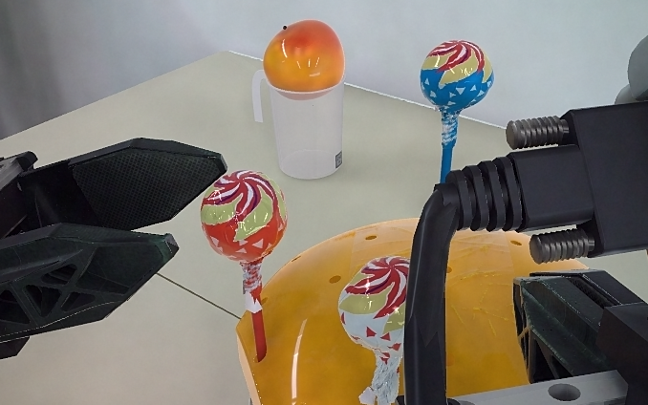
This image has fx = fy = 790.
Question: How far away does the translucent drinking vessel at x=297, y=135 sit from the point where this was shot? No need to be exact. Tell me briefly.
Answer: Its depth is about 0.75 metres.

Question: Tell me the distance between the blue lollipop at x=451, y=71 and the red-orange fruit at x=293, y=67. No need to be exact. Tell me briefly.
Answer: Around 0.47 metres.

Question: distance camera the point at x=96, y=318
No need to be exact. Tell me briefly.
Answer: It's about 0.22 metres away.

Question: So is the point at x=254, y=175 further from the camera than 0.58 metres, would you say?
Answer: no

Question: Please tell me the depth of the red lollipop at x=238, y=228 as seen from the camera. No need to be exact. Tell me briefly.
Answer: Around 0.22 metres.

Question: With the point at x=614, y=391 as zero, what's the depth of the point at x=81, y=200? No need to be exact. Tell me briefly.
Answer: 0.13 metres more distance.

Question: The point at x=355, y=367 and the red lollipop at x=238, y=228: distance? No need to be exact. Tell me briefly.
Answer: About 0.06 metres.

